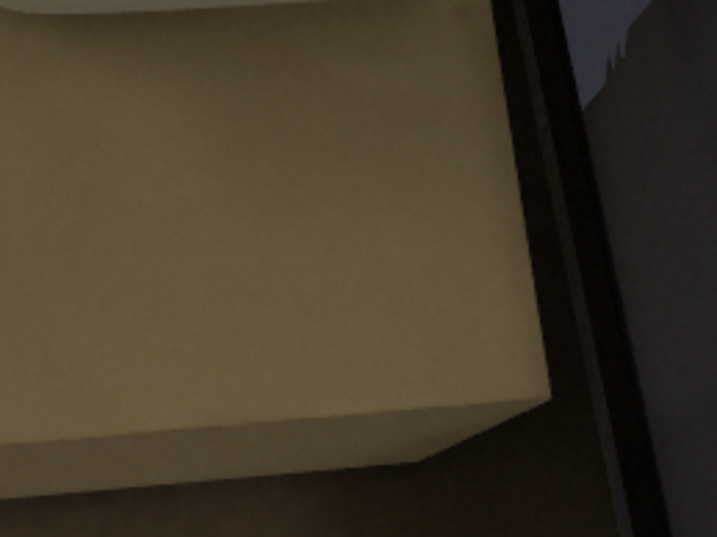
Which is closer to the camera if you compare point (552, 34) and point (339, 391)?
Answer: point (339, 391)
What distance separates point (671, 76) from the camera?
Answer: 14.3 in
From this vantage point, how far off is point (156, 114)?
Answer: 15.2 in
